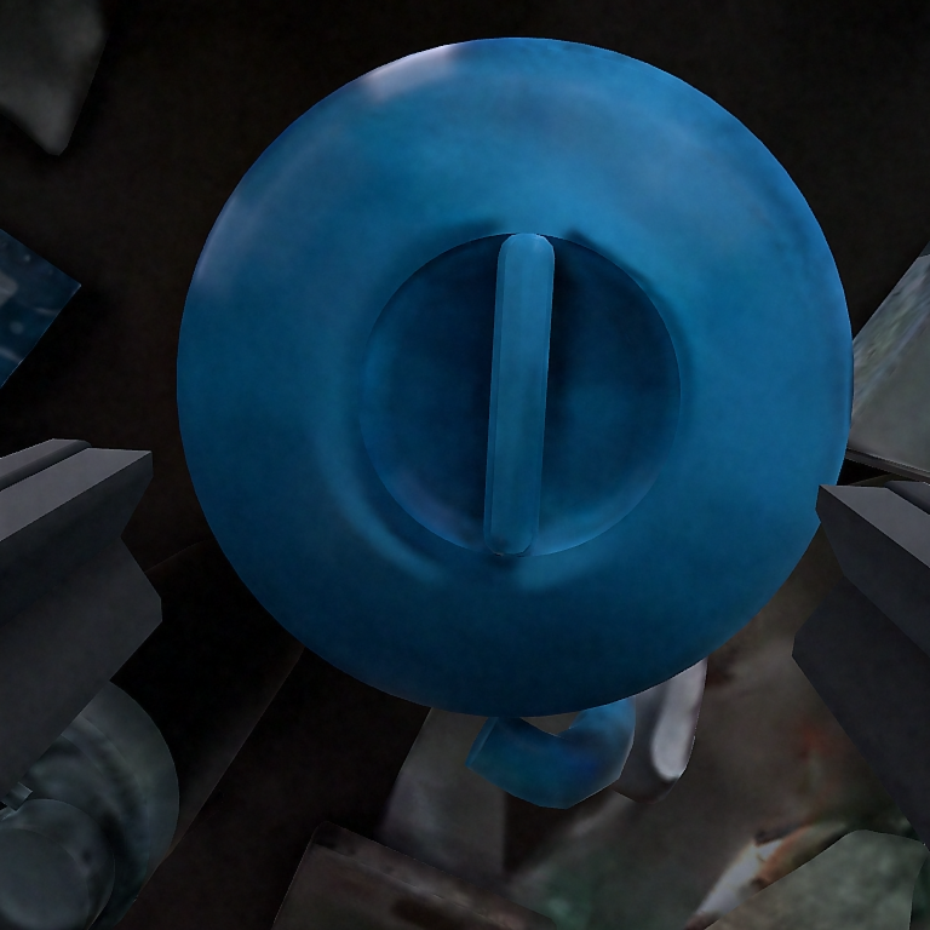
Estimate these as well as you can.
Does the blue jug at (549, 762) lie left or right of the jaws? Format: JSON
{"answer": "right"}
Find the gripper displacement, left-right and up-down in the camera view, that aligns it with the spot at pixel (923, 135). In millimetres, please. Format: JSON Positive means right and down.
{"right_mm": 171, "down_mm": -78}
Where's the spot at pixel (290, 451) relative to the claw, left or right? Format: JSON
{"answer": "left"}
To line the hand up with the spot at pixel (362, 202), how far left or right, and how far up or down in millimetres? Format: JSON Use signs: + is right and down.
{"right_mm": -23, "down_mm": -43}
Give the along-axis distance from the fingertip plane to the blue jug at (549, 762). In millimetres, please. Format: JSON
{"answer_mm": 52}
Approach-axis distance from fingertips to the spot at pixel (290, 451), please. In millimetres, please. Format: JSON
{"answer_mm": 44}
